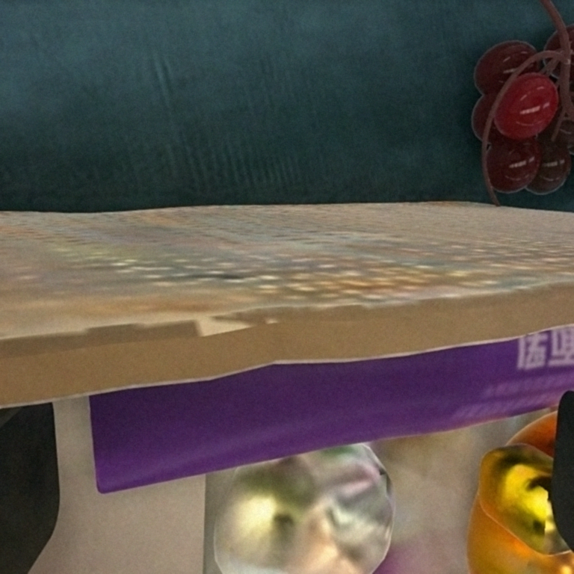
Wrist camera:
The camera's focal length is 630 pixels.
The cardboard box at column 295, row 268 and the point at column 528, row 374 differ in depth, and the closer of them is the cardboard box at column 295, row 268.
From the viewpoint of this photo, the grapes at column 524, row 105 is 19.3 cm away.
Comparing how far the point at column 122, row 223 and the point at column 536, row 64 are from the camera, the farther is the point at column 536, row 64.
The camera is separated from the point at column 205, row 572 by 14.1 cm.
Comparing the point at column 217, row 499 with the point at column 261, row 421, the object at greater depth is the point at column 217, row 499.
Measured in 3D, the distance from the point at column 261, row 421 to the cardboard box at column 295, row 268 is 5.1 cm.
